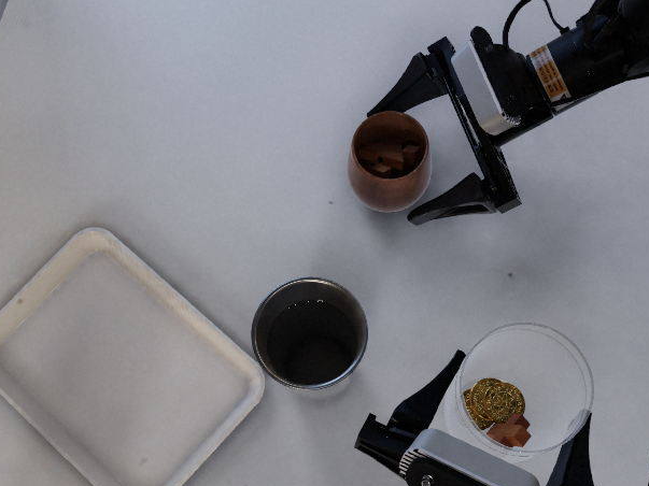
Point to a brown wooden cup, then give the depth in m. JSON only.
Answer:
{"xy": [382, 122], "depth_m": 0.799}

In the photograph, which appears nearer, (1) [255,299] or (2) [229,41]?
(1) [255,299]

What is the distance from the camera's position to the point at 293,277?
81.7 cm

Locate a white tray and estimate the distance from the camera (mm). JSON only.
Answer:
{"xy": [102, 396], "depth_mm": 785}

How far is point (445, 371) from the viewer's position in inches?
22.96

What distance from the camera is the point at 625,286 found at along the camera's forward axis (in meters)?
0.798

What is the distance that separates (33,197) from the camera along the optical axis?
2.822 ft

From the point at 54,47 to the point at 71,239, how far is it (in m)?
0.218

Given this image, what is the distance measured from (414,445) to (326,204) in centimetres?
39.7

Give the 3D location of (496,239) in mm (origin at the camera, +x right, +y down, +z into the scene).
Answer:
(158, -2, 820)

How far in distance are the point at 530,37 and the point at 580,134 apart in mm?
113

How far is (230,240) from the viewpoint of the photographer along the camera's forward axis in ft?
2.735

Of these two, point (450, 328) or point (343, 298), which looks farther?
point (450, 328)

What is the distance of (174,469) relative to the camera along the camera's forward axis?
75.8 cm

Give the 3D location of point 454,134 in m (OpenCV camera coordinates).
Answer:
(0.123, -0.101, 0.858)

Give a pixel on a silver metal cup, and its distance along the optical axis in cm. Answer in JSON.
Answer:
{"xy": [321, 357], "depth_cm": 70.1}

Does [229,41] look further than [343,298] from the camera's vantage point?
Yes

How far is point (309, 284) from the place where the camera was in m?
0.688

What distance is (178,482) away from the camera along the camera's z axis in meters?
0.739

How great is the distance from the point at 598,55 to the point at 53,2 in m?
0.548
